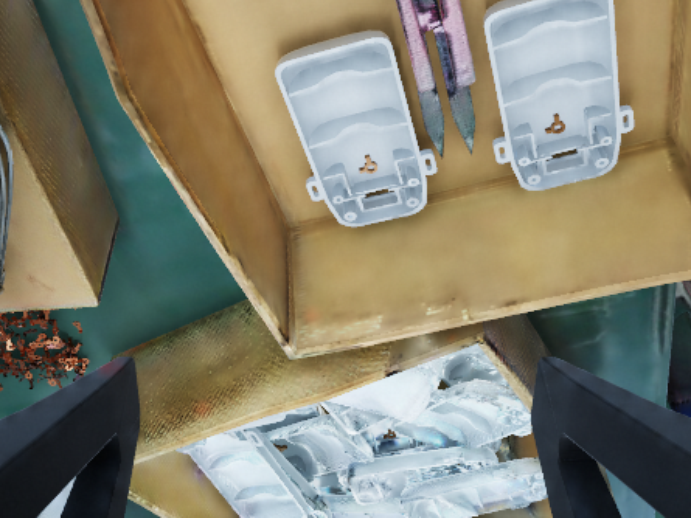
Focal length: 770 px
What's the sideways correction so the jaws line up with the point at (466, 253)? Answer: Right 5.9cm.
What's the sideways correction so the jaws line up with the point at (406, 462)? Answer: Right 4.9cm.
What's the sideways correction so the jaws line up with the point at (434, 41)? Answer: Right 4.1cm.
Looking down the gripper's axis, how far ahead of the tips is the point at (406, 462)? Answer: 22.0cm.
Tell me how much farther the gripper must advance to line up with the point at (466, 253). Answer: 16.5cm.
